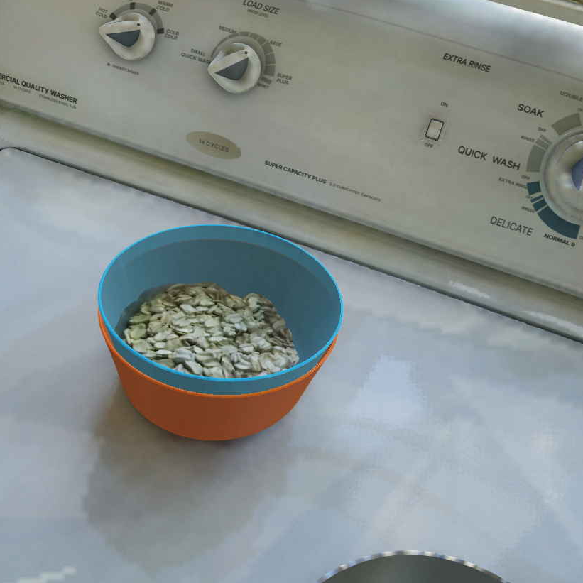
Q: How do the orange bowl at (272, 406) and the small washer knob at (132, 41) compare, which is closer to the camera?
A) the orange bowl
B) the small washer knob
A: A
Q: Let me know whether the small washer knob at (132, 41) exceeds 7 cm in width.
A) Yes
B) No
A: B
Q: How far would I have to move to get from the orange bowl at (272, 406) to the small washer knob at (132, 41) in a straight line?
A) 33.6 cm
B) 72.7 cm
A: A
